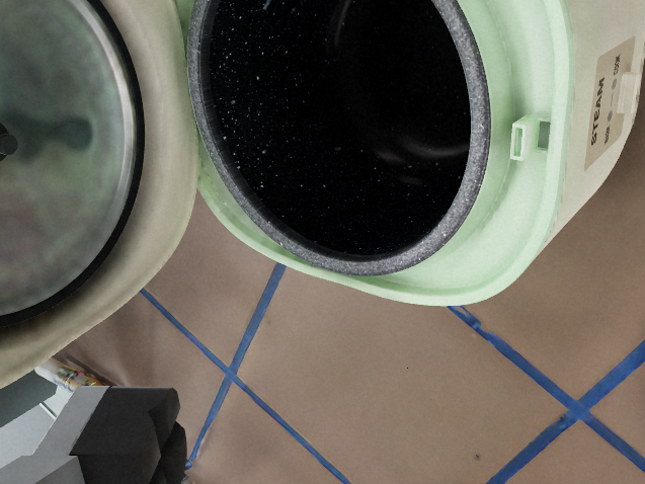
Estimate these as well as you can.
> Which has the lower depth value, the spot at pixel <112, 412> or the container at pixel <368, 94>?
spot at pixel <112, 412>
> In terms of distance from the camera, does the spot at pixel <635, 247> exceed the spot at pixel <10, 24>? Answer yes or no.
yes
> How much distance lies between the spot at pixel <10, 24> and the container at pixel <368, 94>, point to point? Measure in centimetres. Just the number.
17.8
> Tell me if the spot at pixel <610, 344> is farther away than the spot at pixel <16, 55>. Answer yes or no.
yes
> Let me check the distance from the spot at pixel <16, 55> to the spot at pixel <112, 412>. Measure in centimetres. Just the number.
20.0
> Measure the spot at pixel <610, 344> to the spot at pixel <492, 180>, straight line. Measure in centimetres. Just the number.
22.5
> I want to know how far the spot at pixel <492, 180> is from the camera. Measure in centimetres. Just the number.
24.8
